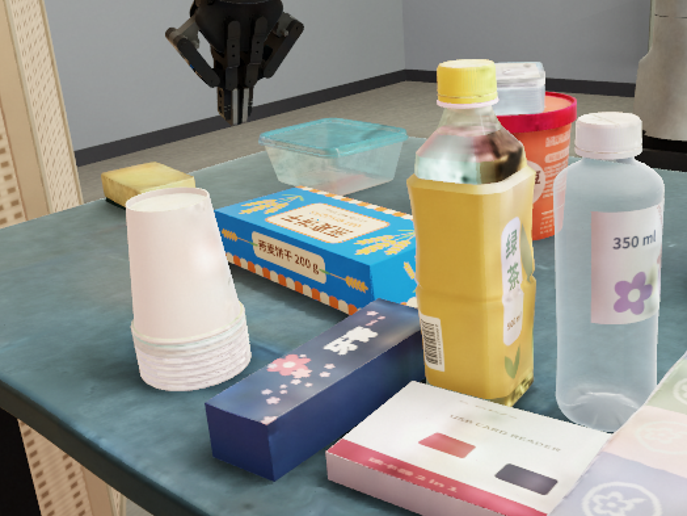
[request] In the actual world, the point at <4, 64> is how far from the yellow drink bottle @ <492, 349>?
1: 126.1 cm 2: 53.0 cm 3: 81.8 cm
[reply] 3: 81.8 cm
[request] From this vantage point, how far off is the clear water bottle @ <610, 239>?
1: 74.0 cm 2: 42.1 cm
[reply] 2: 42.1 cm
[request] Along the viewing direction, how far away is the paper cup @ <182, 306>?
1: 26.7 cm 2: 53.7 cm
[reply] 2: 53.7 cm
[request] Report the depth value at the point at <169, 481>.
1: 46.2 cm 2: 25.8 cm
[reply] 1: 46.2 cm
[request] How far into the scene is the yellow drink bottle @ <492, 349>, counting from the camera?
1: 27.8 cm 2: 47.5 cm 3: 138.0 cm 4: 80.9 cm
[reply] 2: 47.5 cm
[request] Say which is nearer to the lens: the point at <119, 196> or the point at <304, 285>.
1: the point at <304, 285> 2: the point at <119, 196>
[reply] 1: the point at <304, 285>
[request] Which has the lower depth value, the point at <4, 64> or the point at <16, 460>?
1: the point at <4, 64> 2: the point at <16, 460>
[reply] 2: the point at <16, 460>
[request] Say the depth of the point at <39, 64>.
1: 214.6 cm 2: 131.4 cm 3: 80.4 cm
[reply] 2: 131.4 cm
